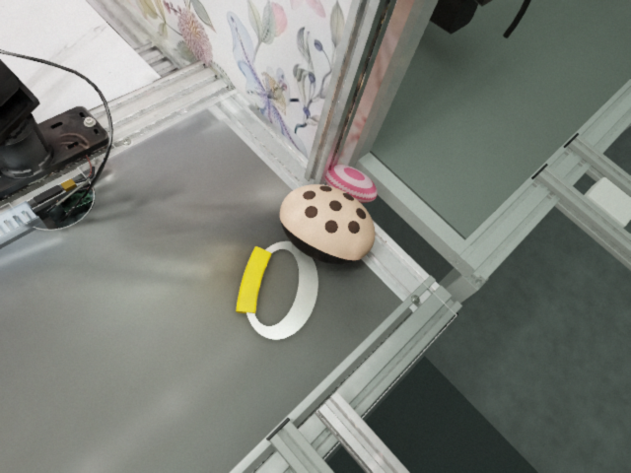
What's the camera depth reading for pixel (106, 72)? Report lengths in cm. Round it.
70
What's the camera depth reading for the spotted dome near (317, 233)? Report lengths in cm. Round it.
56
What's the camera depth reading for pixel (77, 85)? Report lengths in cm. Round it.
68
What's the camera depth reading for pixel (375, 439)? Report lengths in cm. Round it.
50
What's the camera depth reading for pixel (359, 420)? Report lengths in cm. Round it.
50
What's the camera depth reading for pixel (346, 190)? Report lengths in cm. Round it.
64
Tell me how far into the scene pixel (71, 176) sits, measured from the camera. Report lengths in cm. Round it.
61
Can you tell how far pixel (287, 127) is from the camera? Report lengths in cm. Round it.
69
